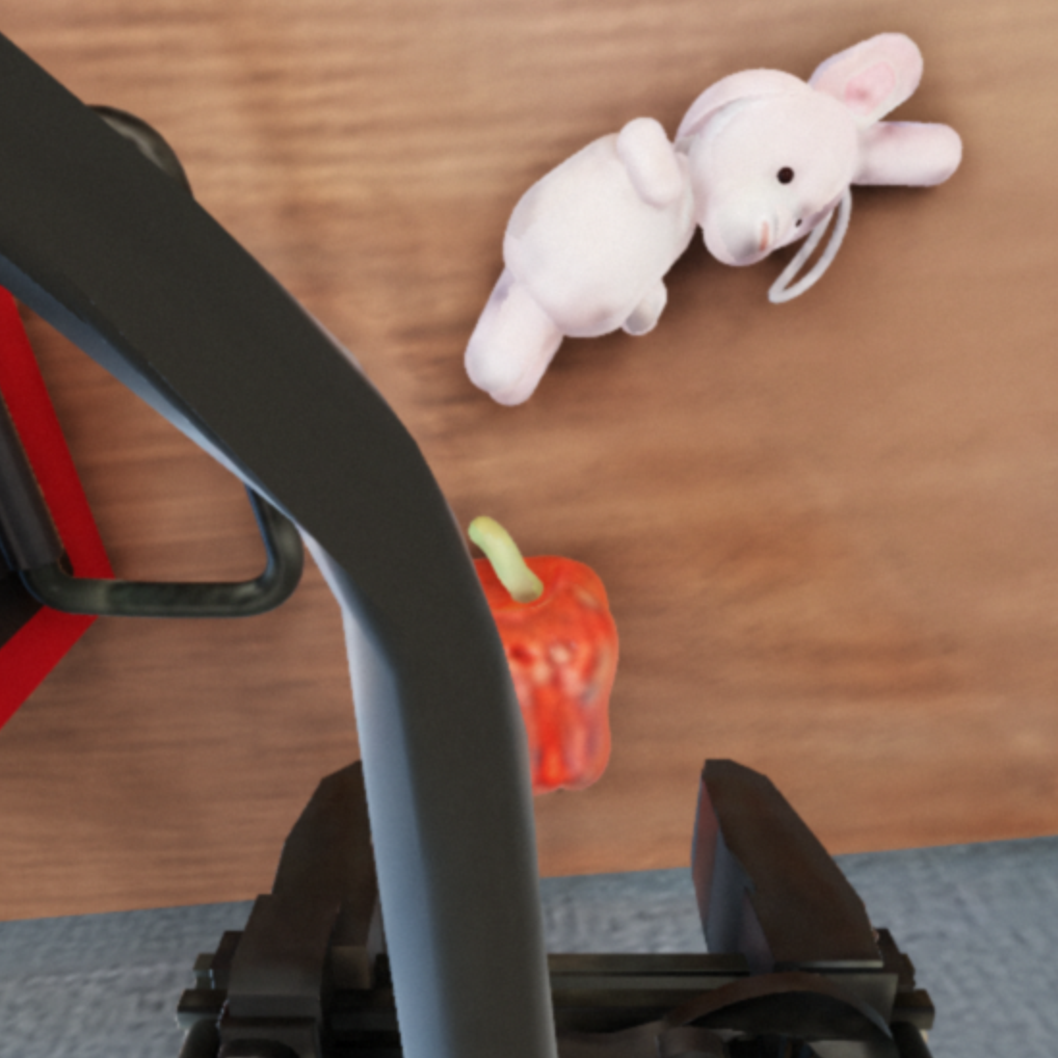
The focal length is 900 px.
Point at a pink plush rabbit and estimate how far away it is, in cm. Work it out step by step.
Pixel: (579, 251)
Opposite edges: (482, 314), (904, 121)
Apparent size = sqrt((904 - 482)^2 + (314 - 121)^2) = 464 px
Physical size ≈ 9.5 cm
Distance from the camera = focal length * physical size / apparent size = 900 * 9.5 / 464 = 18.4 cm
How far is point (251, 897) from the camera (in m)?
0.297
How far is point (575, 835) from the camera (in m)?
0.285
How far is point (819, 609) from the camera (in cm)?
24.9
